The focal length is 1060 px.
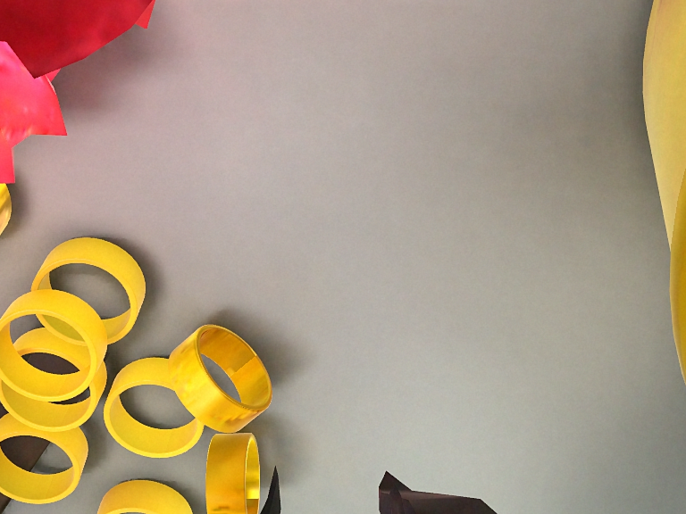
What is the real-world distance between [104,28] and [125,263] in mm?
85

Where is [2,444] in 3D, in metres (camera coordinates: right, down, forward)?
(-0.089, 0.049, 0.278)

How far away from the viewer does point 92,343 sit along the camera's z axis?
239 mm

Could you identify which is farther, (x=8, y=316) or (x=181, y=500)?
(x=181, y=500)

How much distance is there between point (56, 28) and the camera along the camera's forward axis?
172 mm

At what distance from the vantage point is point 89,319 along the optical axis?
0.242 m

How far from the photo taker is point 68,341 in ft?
0.824

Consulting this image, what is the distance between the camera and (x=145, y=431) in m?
0.273

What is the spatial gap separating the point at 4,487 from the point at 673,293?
0.619 feet

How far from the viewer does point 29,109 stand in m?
0.205

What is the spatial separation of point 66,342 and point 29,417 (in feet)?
0.076

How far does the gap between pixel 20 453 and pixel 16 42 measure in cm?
14.5

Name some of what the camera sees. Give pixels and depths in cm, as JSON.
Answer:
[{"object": "yellow hoop", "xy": [193, 370], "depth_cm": 24.0}]

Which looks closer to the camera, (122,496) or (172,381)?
(172,381)

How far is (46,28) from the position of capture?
0.171 metres

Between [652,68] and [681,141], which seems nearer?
[681,141]

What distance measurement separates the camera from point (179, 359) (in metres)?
0.244

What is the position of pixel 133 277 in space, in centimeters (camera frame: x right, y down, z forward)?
(-4.8, 0.5, 24.6)
